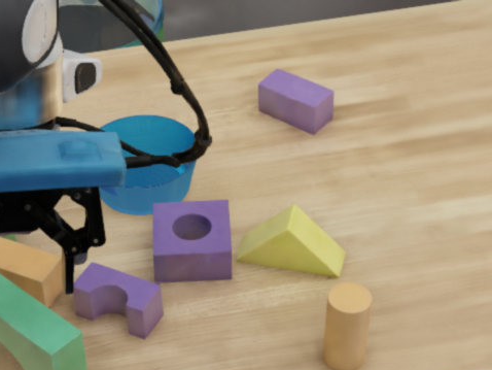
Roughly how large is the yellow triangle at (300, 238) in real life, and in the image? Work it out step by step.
Physical size: about 8.9 cm
Edge pixels: (250, 230), (339, 245)
Apparent size = sqrt((339 - 250)^2 + (245 - 230)^2) = 90 px
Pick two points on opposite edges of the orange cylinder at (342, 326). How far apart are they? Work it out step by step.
Physical size: about 3.7 cm
Edge pixels: (325, 325), (368, 329)
Apparent size = sqrt((368 - 325)^2 + (329 - 325)^2) = 43 px
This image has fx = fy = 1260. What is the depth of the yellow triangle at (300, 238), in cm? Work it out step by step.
Depth = focal length * physical size / apparent size = 1260 * 8.9 / 90 = 124.6 cm
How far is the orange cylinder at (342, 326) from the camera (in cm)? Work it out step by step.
Depth = focal length * physical size / apparent size = 1260 * 3.7 / 43 = 108.4 cm
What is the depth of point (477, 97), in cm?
141.7
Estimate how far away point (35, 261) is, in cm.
119.9
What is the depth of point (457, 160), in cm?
133.8
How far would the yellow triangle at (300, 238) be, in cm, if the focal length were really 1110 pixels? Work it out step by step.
Depth = focal length * physical size / apparent size = 1110 * 8.9 / 90 = 109.8 cm
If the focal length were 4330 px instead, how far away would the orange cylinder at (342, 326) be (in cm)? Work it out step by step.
Depth = focal length * physical size / apparent size = 4330 * 3.7 / 43 = 372.6 cm
